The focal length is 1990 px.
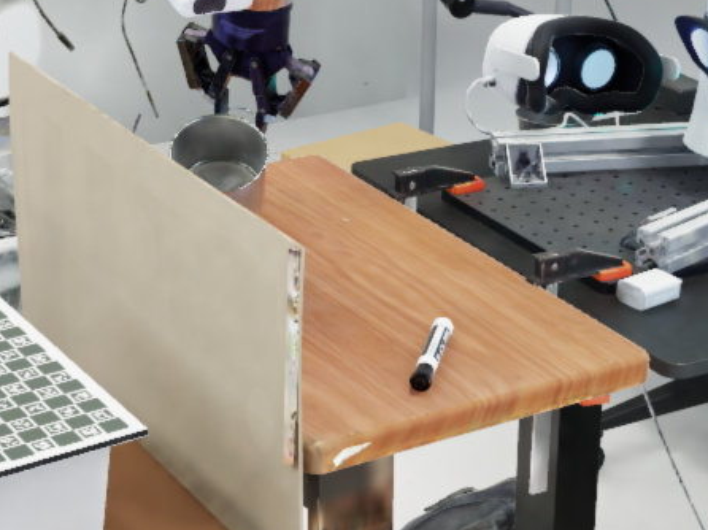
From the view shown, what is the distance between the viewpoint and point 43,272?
6.614 ft

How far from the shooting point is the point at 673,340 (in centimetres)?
181.0

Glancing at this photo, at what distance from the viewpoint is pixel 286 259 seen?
1.539m

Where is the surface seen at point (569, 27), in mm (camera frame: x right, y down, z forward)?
(237, -261, 2184)

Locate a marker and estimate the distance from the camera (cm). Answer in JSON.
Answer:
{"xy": [429, 356], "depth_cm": 169.5}

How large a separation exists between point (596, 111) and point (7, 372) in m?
0.848

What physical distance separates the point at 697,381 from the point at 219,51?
153.2 cm

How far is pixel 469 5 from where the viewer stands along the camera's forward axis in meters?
2.365

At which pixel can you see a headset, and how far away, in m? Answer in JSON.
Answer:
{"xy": [527, 46], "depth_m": 2.162}

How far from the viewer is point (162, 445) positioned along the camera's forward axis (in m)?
1.824

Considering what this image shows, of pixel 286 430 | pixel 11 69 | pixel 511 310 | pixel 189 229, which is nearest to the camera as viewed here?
pixel 286 430

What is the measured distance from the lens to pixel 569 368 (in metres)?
1.712

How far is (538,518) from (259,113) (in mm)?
564

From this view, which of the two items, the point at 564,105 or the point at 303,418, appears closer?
the point at 303,418

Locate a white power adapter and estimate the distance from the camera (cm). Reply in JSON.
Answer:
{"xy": [645, 291], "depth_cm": 186.1}

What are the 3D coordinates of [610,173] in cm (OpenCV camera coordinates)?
(28.2, -10.1, 218.5)

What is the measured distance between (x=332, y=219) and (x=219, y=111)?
0.172 m

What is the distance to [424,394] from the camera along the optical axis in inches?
65.59

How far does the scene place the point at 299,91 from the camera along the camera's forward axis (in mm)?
1887
